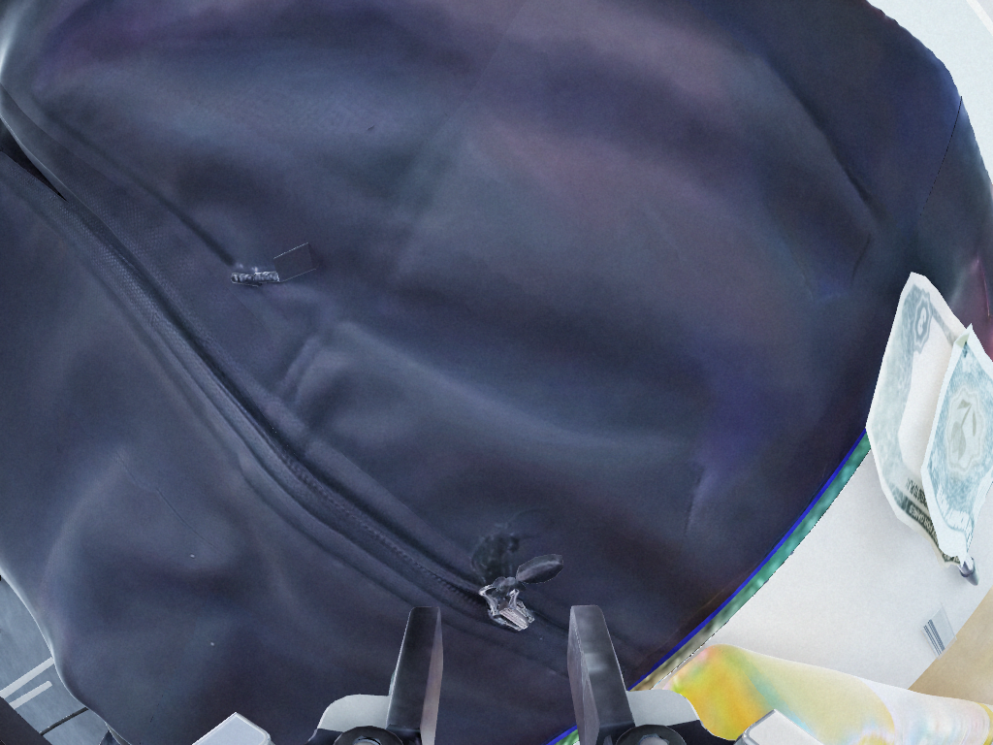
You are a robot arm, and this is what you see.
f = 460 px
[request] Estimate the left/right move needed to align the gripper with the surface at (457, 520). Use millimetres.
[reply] left: 12 mm
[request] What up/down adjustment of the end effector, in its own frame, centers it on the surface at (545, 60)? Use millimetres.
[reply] up: 135 mm
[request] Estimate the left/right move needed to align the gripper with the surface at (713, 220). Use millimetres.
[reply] right: 52 mm
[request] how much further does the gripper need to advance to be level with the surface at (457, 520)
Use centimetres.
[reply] roughly 2.3 cm
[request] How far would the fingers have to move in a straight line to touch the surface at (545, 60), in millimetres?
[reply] roughly 136 mm
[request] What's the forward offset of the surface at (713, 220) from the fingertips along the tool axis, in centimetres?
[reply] roughly 2.2 cm
